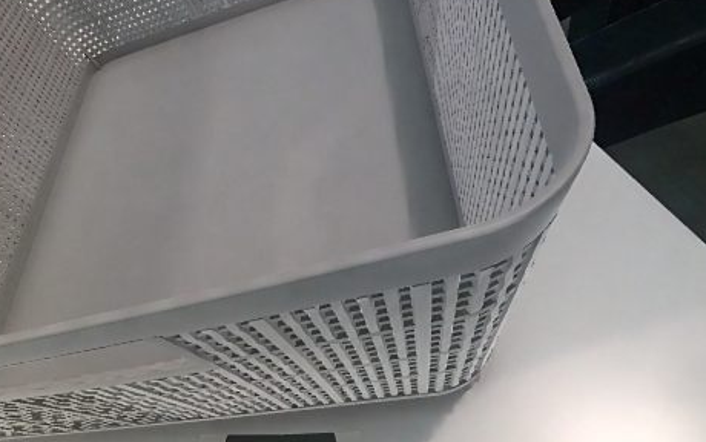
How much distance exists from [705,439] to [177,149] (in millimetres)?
300

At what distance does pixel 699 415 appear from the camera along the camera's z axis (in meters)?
0.164

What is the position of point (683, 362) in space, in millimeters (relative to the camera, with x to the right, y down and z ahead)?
(115, 51, 175)

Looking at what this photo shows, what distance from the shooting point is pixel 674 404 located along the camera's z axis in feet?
0.549

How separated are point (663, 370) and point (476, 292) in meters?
0.119

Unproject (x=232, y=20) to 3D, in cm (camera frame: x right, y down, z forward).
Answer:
(-9.8, -15.7, 38.4)

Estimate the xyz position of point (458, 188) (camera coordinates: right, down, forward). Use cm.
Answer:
(4.6, -1.3, 22.2)

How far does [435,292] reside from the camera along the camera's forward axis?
99 mm

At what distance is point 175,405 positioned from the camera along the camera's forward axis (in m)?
0.163

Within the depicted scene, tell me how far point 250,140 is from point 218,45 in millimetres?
119

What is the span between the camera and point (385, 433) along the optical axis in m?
0.179

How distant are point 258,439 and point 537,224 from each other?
6.0 centimetres

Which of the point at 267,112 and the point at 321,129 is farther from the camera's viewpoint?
the point at 267,112

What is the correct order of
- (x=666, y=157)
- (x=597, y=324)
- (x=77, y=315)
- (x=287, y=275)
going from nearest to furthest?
(x=287, y=275)
(x=597, y=324)
(x=77, y=315)
(x=666, y=157)

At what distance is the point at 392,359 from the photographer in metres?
0.135

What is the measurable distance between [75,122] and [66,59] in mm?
55

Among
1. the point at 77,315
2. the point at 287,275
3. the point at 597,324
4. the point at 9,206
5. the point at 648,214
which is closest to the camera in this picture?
the point at 287,275

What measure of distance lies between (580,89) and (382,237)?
0.146 meters

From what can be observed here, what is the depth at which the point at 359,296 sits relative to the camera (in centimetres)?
9.3

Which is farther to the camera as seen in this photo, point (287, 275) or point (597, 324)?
point (597, 324)

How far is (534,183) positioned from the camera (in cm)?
11.5

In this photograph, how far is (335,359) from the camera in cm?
13.3

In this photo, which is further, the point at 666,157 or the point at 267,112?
the point at 666,157
